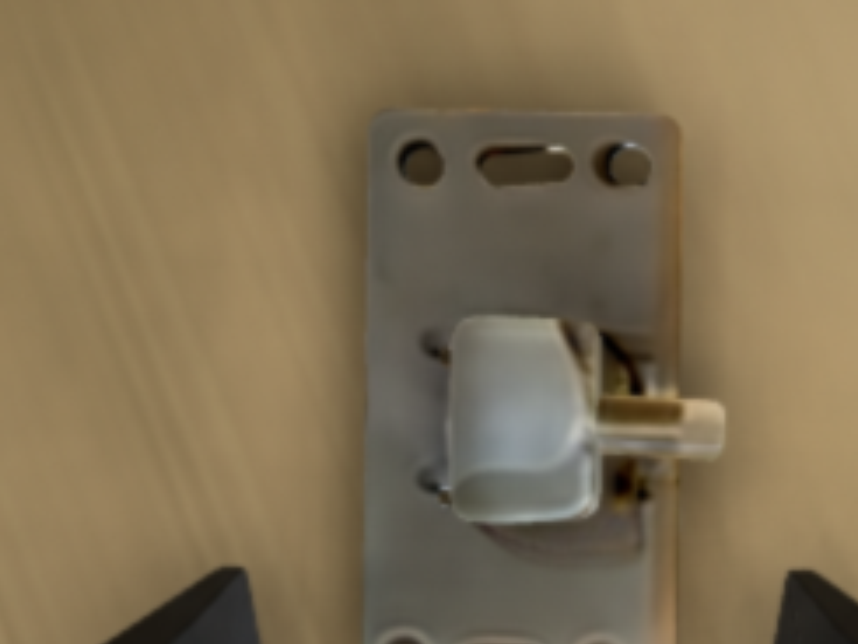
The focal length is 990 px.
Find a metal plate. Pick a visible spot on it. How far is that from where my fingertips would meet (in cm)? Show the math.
Where the fingertips would meet: pixel (516, 610), depth: about 11.5 cm
Metal plate: pixel (593, 498), depth: about 11.4 cm
Forward = object depth - fingertip depth = 11.4 - 11.5 = -0.1 cm
Right of the fingertips: about 0.9 cm
Down from the fingertips: about -1.3 cm
Straight-line distance = sqrt(forward^2 + right^2 + down^2) = sqrt((-0.1)^2 + 0.9^2 + (-1.3)^2) = 1.6 cm
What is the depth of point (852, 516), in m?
0.128
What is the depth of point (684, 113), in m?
0.129
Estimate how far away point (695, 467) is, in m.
0.128
